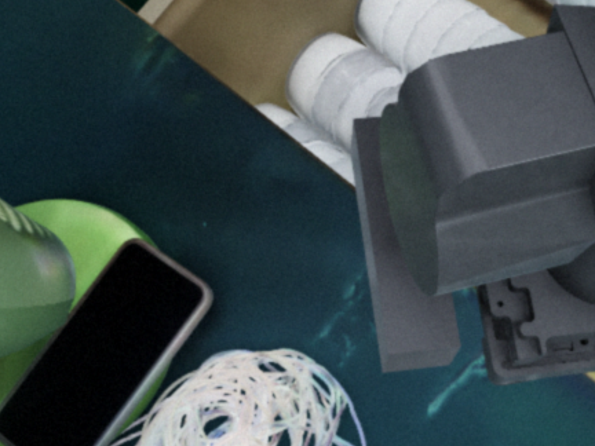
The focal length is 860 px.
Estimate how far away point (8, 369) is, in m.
0.61
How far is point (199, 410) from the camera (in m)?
0.58
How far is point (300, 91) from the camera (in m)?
1.00
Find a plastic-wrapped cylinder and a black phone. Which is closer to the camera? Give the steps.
Plastic-wrapped cylinder: pixel (327, 102), depth ≈ 98.2 cm
Black phone: pixel (87, 347), depth ≈ 59.0 cm
Compare the depths: 59.0 < 98.2
Closer to the camera: black phone
